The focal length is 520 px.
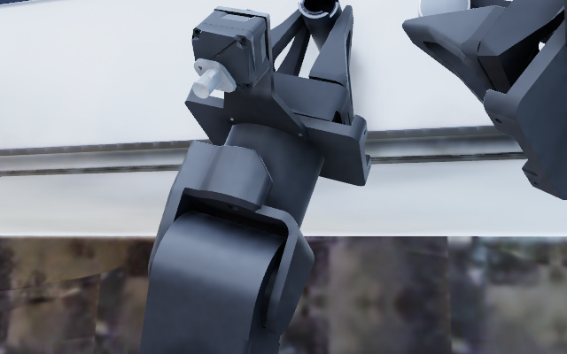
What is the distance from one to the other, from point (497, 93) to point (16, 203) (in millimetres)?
934

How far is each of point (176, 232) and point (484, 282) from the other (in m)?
1.183

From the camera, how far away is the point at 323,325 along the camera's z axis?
1358 mm

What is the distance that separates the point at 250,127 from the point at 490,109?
13.6cm

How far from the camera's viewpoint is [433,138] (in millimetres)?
356

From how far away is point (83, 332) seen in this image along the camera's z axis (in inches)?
60.21

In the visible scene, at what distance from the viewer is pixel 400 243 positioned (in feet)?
4.430

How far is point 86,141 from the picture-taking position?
404 millimetres

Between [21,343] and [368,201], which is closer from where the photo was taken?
[368,201]

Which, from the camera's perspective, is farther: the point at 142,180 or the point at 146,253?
the point at 146,253

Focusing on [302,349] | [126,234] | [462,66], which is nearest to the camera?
[462,66]

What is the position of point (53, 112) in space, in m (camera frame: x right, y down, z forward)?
(-0.186, -0.052, 0.417)

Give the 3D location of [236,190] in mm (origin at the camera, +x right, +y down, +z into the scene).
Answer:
(-23, 7, 254)

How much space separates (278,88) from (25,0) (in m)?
0.298

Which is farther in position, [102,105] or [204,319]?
[102,105]

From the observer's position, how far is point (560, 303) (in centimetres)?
123.0

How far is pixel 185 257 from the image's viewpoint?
253mm

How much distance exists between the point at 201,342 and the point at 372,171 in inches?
14.60

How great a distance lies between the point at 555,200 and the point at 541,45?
0.489 m

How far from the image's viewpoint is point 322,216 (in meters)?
0.989

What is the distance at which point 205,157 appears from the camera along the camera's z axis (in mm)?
273

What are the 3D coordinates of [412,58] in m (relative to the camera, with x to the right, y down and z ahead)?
(0.087, -0.080, 0.350)

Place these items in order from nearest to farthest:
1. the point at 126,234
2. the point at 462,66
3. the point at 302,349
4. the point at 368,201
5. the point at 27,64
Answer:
the point at 462,66, the point at 27,64, the point at 368,201, the point at 302,349, the point at 126,234
